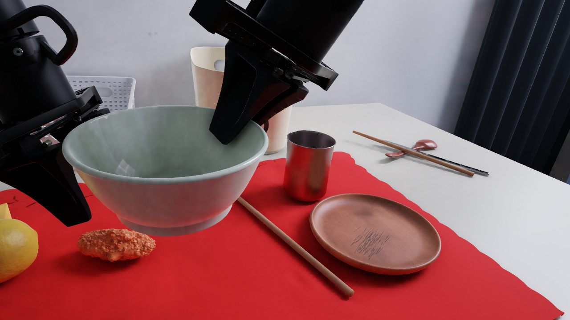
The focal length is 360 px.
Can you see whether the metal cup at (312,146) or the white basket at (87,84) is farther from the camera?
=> The white basket
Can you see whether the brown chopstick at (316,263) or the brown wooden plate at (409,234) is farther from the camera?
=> The brown wooden plate
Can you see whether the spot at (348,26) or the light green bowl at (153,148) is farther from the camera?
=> The spot at (348,26)
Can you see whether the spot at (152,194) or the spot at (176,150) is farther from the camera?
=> The spot at (176,150)
